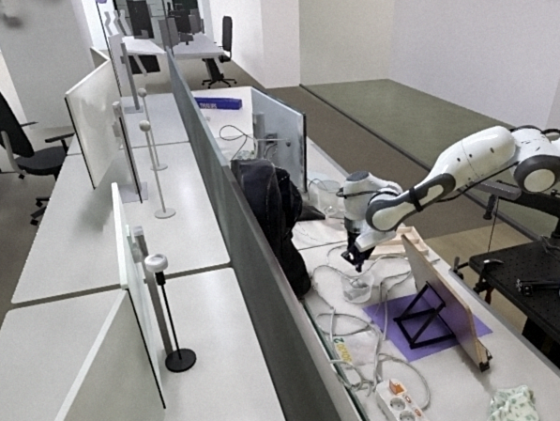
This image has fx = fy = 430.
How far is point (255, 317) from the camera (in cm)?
131.9
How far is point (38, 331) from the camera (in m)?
1.378
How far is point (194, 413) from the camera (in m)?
1.110
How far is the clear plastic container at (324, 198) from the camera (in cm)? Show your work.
Real span ~ 16.0 cm
Opposite edges: (328, 180), (328, 214)
Span in pixels = 214 - 180 = 34 px
Depth = focal length * real span / span in pixels = 430 * 16.0 / 34 = 202.4 cm
